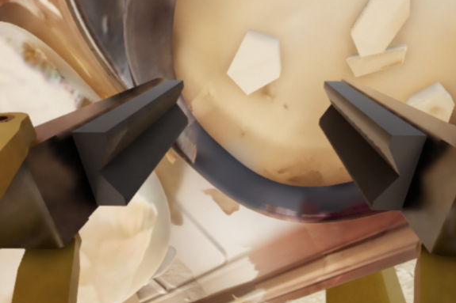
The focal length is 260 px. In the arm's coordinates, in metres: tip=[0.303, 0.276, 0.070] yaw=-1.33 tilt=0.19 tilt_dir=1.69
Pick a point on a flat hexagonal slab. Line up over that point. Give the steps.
Flat hexagonal slab: at (381, 6)
Spot straight below the gripper: (275, 77)
Error right in the picture ≈ 0.063 m
Error up in the picture ≈ 0.044 m
Picture right, in the arm's axes = (cos(yaw), sin(yaw)) = (cos(-1.33), sin(-1.33)) = (0.238, -0.971)
Picture up, in the arm's axes = (-sin(yaw), cos(yaw)) = (0.971, 0.238)
Move = error right × picture right + error up × picture up = 0.063 × (0.238, -0.971) + 0.044 × (0.971, 0.238) = (0.058, -0.051) m
New position = tip + move = (0.303, 0.276) + (0.058, -0.051) = (0.361, 0.225) m
Distance to move = √(0.058² + (-0.051)²) = 0.077 m
Lined up already (within 0.02 m)? 0.077 ≥ 0.02, so no
